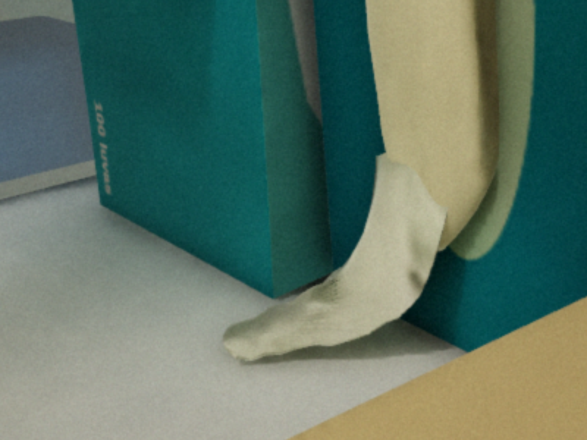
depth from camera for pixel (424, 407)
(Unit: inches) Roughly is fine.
7 inches
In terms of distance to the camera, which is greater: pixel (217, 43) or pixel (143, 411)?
pixel (217, 43)
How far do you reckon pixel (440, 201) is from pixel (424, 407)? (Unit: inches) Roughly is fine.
5 inches
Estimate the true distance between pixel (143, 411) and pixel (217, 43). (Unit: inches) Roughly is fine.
5 inches
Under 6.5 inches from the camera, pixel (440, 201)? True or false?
false
